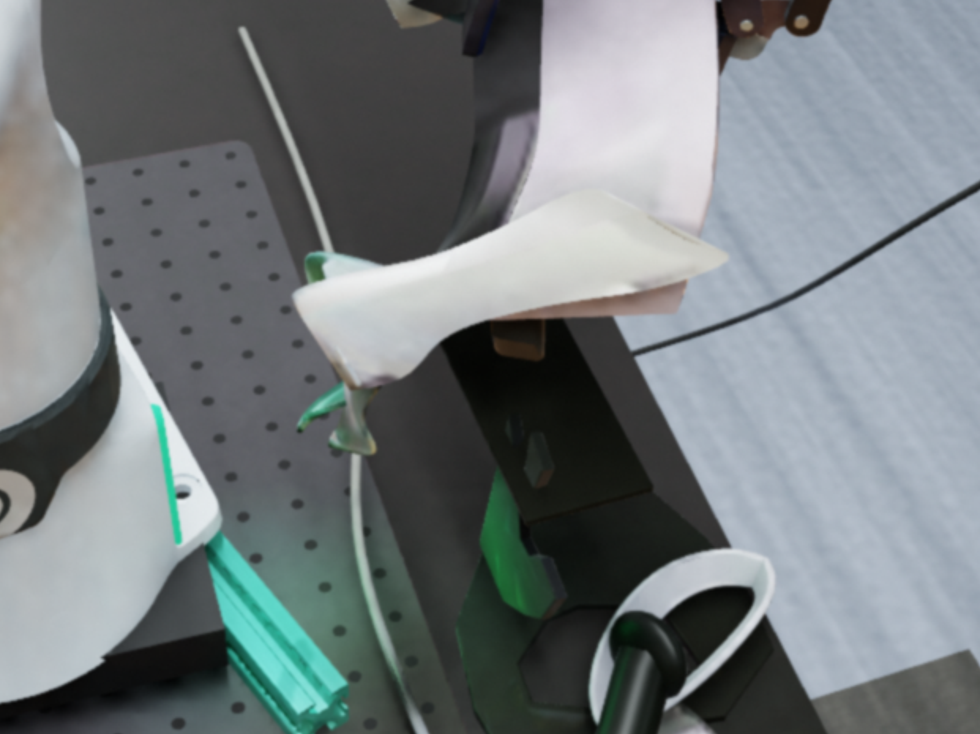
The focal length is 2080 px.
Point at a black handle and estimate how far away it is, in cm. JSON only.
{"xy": [644, 649], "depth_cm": 87.9}
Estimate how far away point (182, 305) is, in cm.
106.1
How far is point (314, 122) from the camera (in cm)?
119.7
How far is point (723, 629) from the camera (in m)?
0.94
